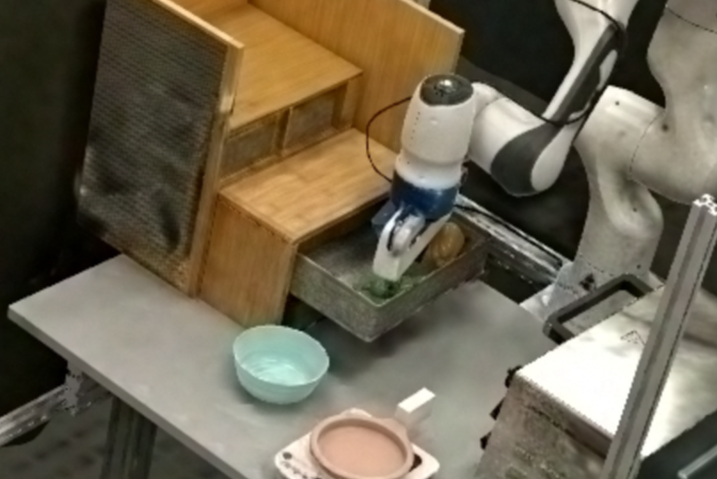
<question>Quick check: the turquoise bowl at [285, 353] wider than 0.3 m? Return a boolean.</question>
<answer>false</answer>
